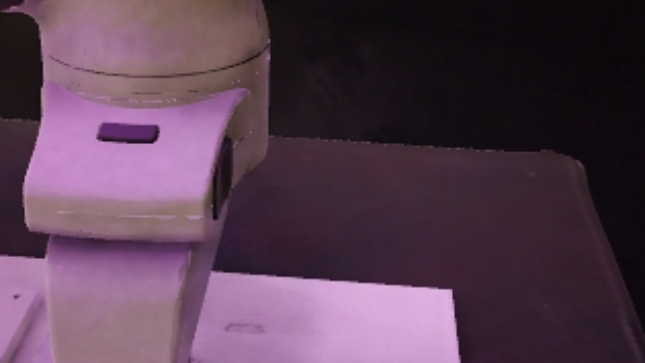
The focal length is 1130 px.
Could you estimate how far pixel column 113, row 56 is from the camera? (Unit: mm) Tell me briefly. Looks like 392 mm.
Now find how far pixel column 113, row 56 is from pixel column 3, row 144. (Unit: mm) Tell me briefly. Roughly 461 mm in a straight line.
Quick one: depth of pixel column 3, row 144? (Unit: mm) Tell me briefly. Somewhere near 823 mm.
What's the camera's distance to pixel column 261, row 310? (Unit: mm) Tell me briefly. Depth: 617 mm.
